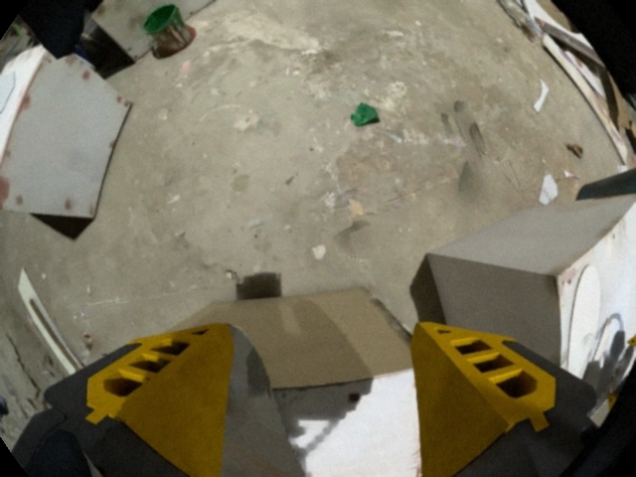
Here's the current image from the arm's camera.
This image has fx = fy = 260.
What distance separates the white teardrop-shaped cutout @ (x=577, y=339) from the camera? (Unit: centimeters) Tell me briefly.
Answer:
Around 15 cm.
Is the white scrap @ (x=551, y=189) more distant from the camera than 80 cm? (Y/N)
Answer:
N
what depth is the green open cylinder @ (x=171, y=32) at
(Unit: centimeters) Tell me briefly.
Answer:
About 40 cm from the camera.
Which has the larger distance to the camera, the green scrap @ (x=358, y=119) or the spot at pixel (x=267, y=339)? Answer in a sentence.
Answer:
The green scrap @ (x=358, y=119), it's more distant.
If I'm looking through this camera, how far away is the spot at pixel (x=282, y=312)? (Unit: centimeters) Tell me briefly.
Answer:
Looks like 37 cm.
